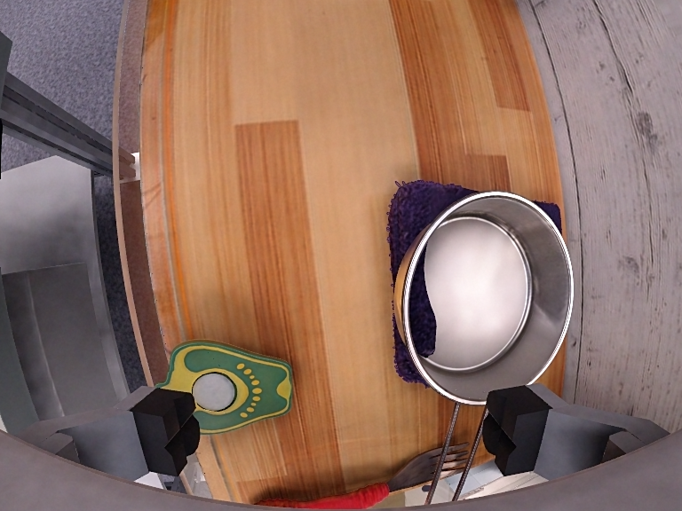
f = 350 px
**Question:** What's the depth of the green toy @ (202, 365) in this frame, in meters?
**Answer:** approximately 0.129 meters

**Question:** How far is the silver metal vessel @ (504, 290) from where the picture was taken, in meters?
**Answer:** approximately 0.171 meters

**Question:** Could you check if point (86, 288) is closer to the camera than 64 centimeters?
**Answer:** yes

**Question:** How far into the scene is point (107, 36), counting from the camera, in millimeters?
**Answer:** approximately 546 millimeters

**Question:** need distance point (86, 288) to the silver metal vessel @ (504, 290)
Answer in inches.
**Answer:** approximately 20.1 inches

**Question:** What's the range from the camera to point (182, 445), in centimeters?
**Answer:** approximately 7.0 centimeters

